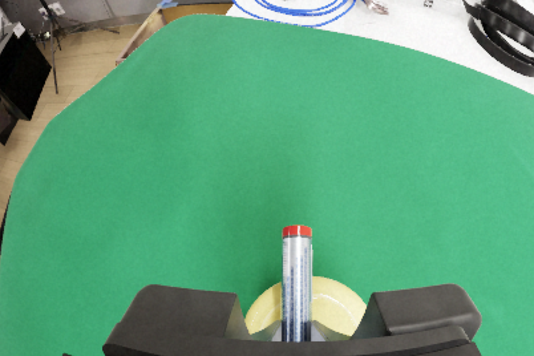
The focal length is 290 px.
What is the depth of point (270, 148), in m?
0.319
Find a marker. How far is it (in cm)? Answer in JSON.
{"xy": [292, 268], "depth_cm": 14.5}
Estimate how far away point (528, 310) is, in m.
0.212
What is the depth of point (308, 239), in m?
0.155
